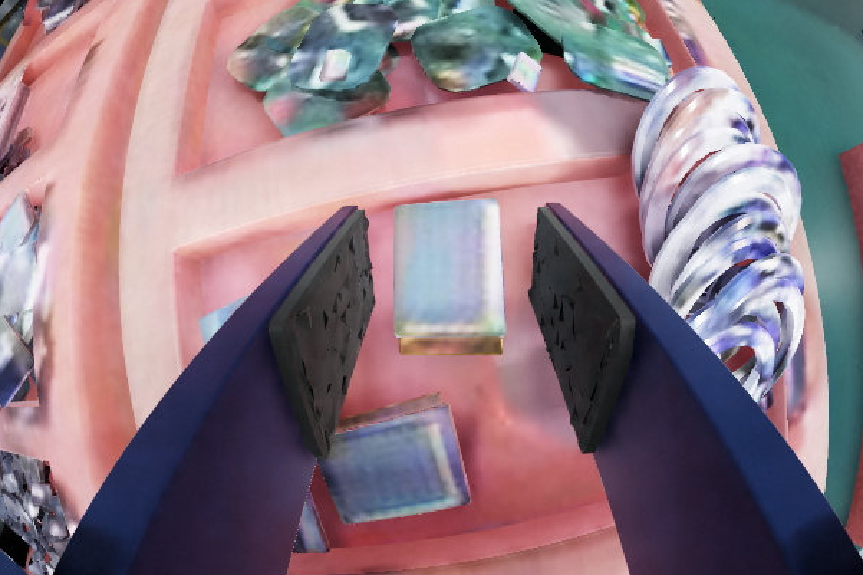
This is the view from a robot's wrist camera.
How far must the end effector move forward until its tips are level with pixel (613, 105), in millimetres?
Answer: Roughly 19 mm
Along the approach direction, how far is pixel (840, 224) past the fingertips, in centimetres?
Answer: Roughly 3.9 cm
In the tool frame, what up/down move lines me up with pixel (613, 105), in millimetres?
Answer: Up: 38 mm
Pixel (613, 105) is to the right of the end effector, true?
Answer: Yep
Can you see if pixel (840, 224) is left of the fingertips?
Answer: Nope
